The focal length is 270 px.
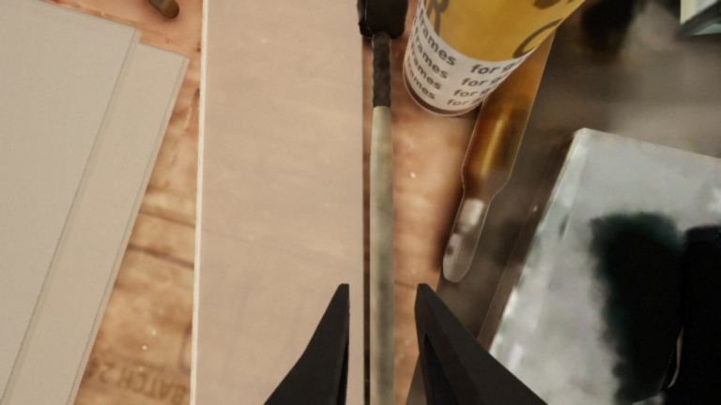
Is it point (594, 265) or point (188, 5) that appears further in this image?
point (188, 5)

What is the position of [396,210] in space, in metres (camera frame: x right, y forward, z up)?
(0.018, 0.134, -0.004)

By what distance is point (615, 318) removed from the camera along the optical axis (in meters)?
0.117

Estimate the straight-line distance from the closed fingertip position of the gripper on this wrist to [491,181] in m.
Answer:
0.068

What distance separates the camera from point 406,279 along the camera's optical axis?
0.132m

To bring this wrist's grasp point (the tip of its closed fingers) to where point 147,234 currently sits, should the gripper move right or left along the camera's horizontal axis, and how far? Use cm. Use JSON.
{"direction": "left", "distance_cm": 11.3}

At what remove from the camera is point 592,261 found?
0.389 ft

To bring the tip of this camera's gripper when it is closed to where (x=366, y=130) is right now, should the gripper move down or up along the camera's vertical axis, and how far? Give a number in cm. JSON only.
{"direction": "up", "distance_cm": 6.9}

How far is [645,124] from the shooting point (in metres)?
0.137

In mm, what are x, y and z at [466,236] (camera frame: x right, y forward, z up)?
(46, 119, -15)

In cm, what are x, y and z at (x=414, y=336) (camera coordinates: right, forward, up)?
(2.6, 13.1, -6.5)

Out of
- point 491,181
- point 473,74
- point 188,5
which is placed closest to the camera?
point 473,74

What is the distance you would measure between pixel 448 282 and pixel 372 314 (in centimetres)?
4.1

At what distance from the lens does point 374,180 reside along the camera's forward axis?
4.85 inches

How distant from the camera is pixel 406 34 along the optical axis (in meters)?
0.140

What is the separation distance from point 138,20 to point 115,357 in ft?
0.561

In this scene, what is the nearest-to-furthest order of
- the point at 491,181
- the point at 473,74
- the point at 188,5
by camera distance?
the point at 473,74 < the point at 491,181 < the point at 188,5

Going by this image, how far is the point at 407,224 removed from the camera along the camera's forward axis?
0.134m

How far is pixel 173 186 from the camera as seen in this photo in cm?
13.6

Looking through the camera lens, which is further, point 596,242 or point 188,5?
point 188,5

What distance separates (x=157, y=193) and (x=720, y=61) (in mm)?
294

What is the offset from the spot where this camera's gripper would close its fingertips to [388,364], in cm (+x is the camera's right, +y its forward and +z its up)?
(0.4, 2.4, -3.8)

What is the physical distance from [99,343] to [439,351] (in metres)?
0.163

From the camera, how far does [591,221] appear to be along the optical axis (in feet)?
0.392

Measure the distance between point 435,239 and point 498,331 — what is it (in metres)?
0.047

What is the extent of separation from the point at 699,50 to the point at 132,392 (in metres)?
0.331

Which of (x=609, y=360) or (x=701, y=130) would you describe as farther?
(x=701, y=130)
